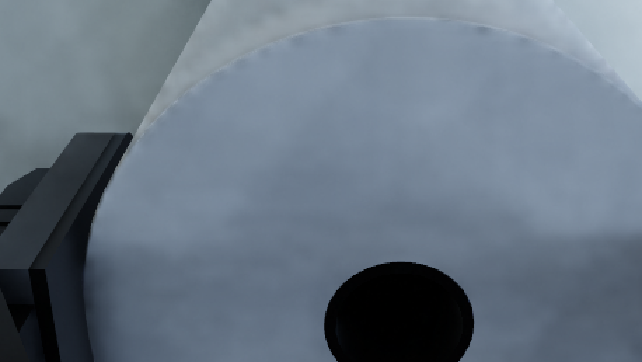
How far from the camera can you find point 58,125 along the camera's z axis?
0.17 meters

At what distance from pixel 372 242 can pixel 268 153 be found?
1.5 centimetres

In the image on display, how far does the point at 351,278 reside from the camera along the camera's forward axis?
92 mm

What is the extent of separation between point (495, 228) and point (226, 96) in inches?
1.22

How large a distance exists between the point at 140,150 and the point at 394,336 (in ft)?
0.13

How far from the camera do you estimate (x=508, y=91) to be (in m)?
0.08

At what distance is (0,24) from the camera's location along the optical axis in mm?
161

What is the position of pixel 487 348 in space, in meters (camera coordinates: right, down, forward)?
(0.019, 0.019, 0.096)

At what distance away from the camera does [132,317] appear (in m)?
0.10

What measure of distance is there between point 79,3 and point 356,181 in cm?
9.6

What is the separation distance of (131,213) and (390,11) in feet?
0.11

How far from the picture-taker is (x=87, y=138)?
11.1 cm

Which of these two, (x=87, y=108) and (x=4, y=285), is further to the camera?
(x=87, y=108)

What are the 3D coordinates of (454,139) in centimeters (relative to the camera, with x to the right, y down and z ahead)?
(1.3, -0.4, 8.5)

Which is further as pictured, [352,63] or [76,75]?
[76,75]

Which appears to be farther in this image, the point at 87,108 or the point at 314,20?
the point at 87,108

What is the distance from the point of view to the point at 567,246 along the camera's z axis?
9.0 cm

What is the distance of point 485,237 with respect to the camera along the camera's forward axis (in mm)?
89

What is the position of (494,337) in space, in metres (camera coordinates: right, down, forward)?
(0.019, 0.017, 0.095)

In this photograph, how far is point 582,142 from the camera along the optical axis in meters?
0.08
